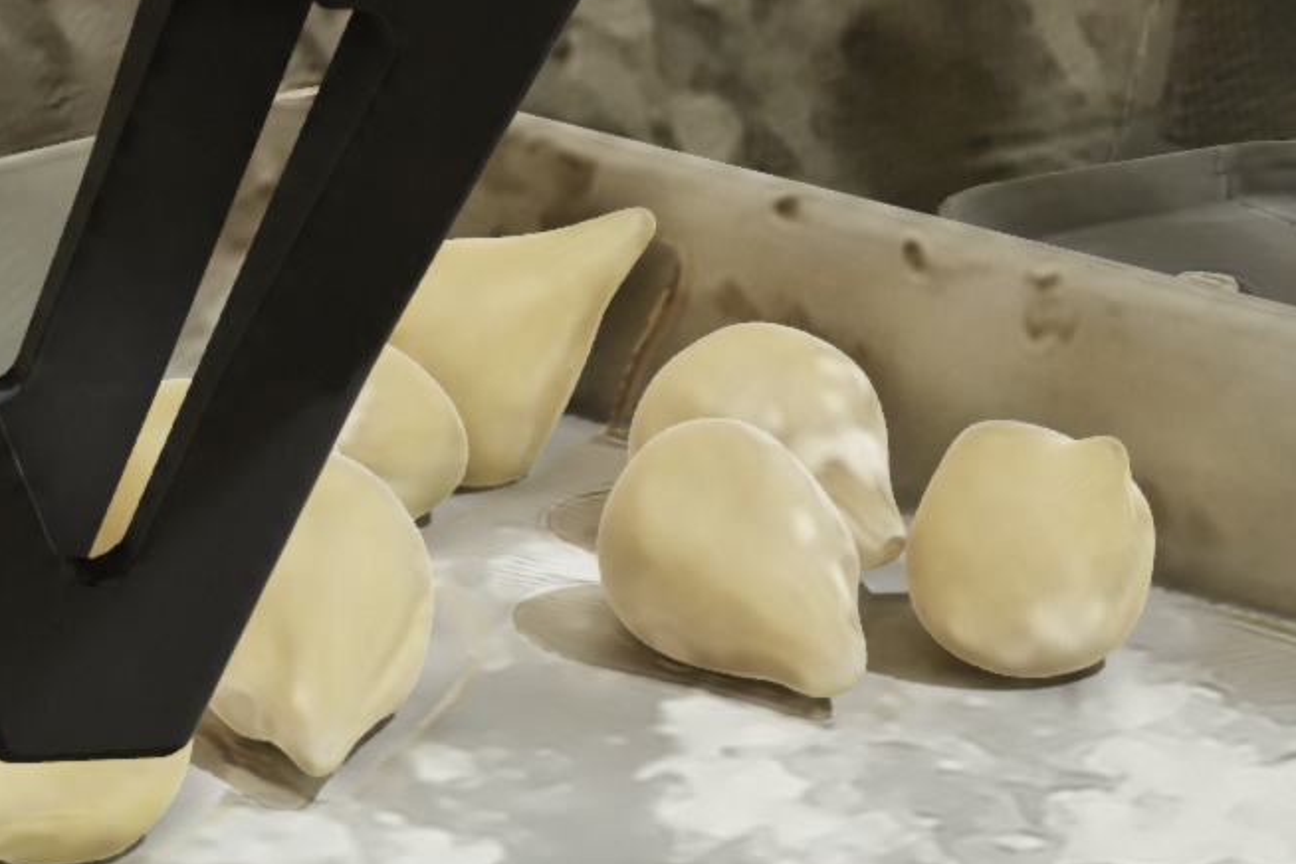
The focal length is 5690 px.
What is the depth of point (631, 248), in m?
0.755
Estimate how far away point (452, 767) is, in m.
0.664
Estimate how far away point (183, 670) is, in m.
0.402
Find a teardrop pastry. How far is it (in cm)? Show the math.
Pixel: (742, 506)
Edges: (602, 514), (857, 579)
Span in pixels = sqrt((857 - 602)^2 + (579 - 514)^2) = 263 px
Actual span ≈ 3.3 cm
Depth = focal length * actual span / span in pixels = 5690 * 3.3 / 263 = 71.4 cm
